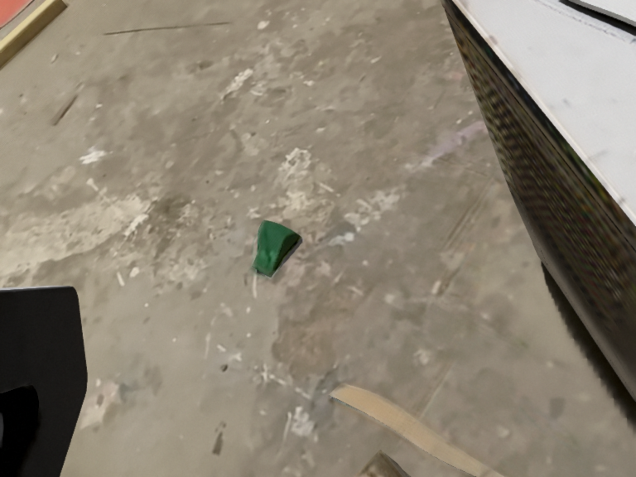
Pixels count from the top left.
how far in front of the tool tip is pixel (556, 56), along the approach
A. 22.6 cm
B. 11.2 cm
A.
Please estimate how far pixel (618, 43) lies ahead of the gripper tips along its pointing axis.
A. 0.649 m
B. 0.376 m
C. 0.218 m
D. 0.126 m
C.
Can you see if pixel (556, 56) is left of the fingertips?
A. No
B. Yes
A.
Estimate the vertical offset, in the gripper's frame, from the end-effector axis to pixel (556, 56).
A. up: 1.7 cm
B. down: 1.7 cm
A.
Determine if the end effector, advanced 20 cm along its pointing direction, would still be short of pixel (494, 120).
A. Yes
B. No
A.
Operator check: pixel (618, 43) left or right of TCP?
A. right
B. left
A.
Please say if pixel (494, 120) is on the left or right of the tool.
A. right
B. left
A.
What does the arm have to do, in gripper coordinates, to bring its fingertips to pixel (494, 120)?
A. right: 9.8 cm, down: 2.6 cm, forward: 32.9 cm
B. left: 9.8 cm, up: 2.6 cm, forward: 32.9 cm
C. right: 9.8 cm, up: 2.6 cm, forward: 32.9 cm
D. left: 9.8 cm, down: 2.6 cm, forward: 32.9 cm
A.
